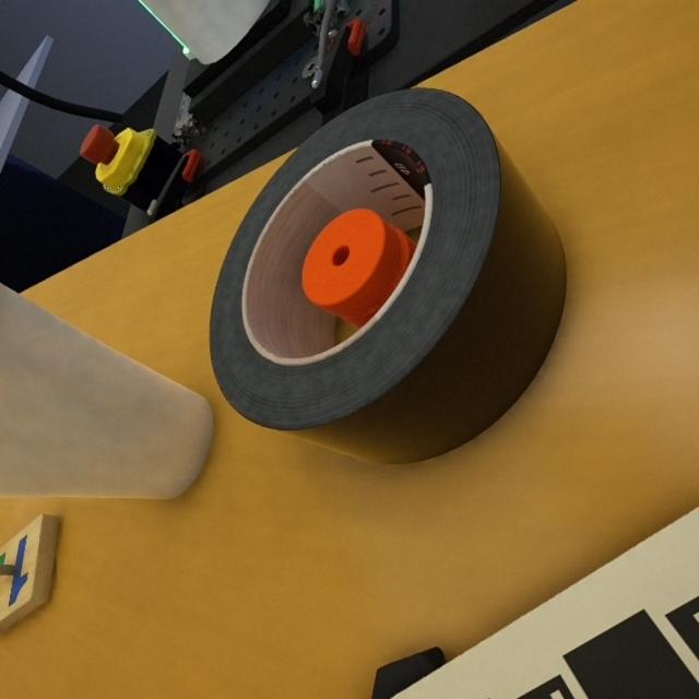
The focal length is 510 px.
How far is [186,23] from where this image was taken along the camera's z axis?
50.2 cm

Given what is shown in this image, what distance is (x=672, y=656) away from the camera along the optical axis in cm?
9.7

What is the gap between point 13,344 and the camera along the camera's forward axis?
177 mm

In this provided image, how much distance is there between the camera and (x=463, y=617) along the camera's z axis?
0.466ft

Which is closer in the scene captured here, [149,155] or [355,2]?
[355,2]

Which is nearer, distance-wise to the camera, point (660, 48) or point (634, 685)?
point (634, 685)

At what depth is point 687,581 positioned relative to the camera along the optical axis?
0.100 meters

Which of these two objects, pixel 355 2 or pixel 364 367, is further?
pixel 355 2

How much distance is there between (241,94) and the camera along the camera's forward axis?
1.795 ft

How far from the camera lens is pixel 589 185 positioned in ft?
0.543

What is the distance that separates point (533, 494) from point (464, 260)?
69 mm

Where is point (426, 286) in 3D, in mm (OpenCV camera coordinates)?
(19, -16, 127)

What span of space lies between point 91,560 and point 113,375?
13.4 centimetres

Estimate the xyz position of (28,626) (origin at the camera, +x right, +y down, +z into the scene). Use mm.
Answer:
(-188, 163, 300)

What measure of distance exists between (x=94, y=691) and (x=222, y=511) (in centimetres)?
10.8

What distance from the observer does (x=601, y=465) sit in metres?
0.133

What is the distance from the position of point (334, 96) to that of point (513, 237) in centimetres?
29.8
